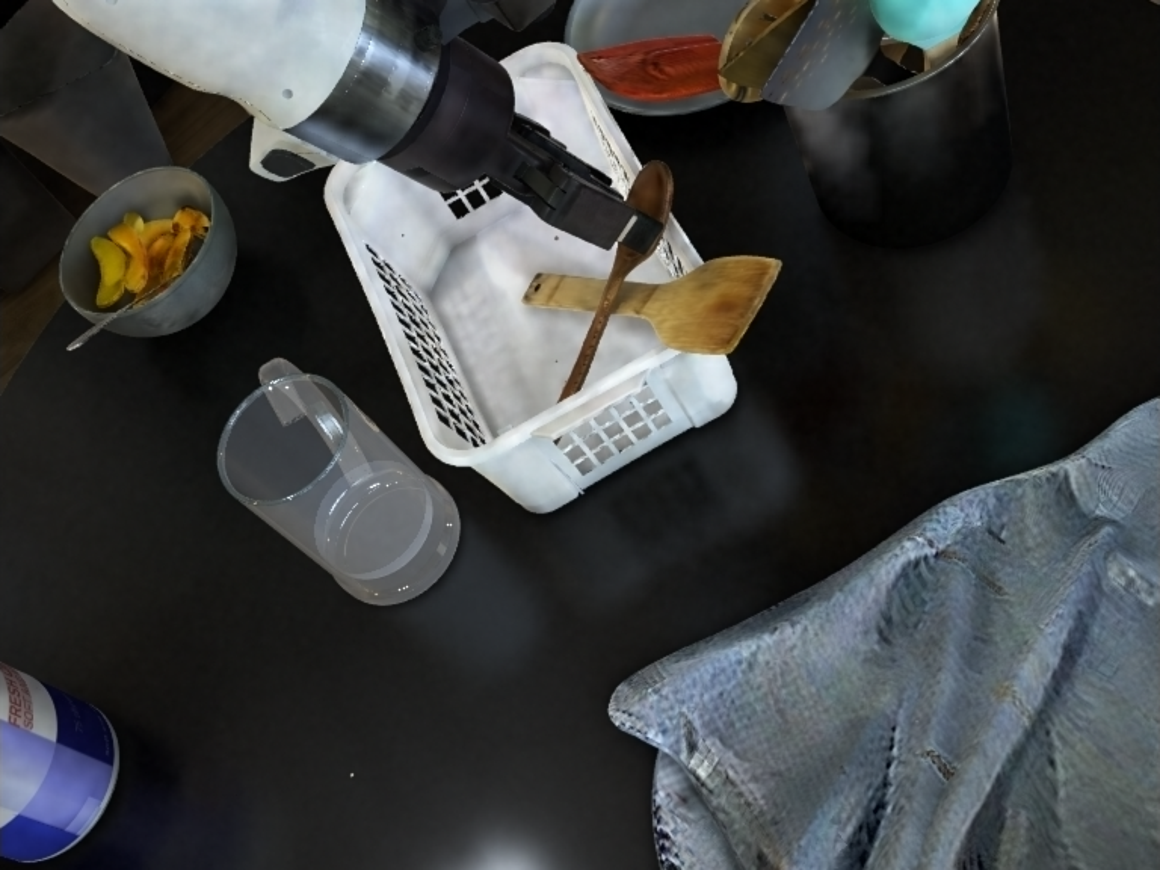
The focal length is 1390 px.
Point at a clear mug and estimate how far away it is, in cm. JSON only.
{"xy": [352, 473], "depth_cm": 80.0}
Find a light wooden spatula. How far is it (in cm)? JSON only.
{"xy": [712, 310], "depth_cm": 74.9}
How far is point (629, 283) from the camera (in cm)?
85.6
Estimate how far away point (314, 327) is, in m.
1.048
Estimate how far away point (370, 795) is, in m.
0.849
